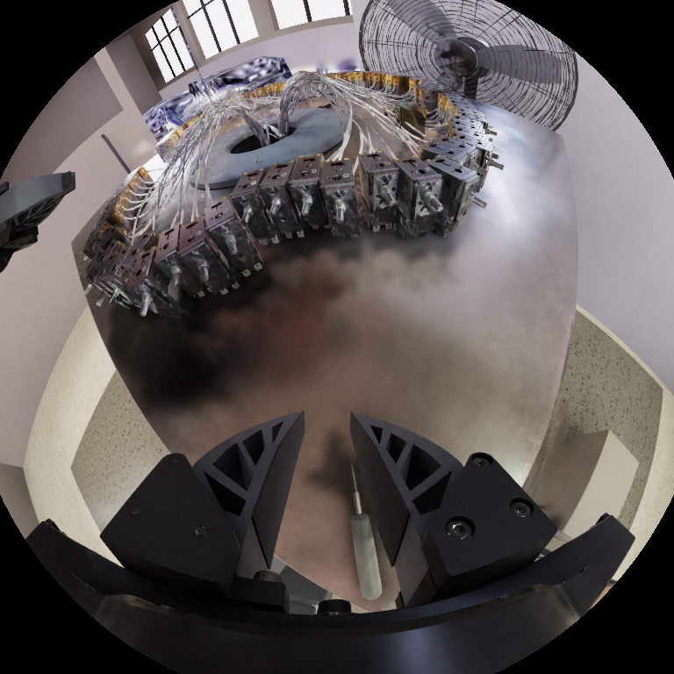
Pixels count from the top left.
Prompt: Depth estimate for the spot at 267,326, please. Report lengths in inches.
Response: Depth: 7.7 in.

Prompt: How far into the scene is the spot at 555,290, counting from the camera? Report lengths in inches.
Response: I'd say 6.7 in.

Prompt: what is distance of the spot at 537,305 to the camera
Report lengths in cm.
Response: Somewhere near 16.9 cm.

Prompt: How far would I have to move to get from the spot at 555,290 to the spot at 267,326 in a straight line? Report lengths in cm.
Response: Around 25.6 cm, point to point.

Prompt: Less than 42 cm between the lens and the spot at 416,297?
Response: Yes

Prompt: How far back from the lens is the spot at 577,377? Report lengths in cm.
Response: The spot at 577,377 sits about 90.4 cm away.

